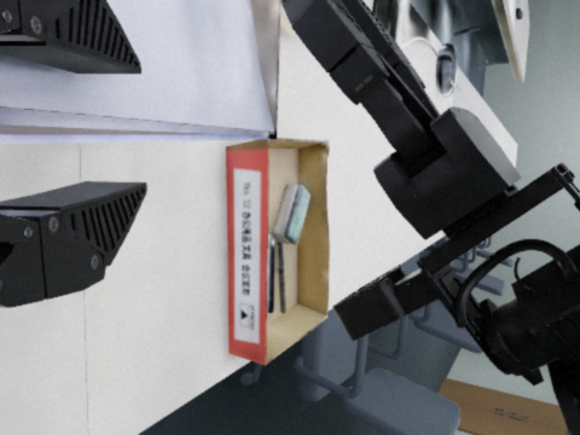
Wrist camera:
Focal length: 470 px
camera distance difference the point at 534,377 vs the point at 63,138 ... 71 mm
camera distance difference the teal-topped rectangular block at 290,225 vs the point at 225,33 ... 489 mm
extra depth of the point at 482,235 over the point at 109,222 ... 103 mm
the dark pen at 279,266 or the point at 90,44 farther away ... the dark pen at 279,266
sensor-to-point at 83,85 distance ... 200 mm
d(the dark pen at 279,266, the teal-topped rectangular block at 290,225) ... 83 mm
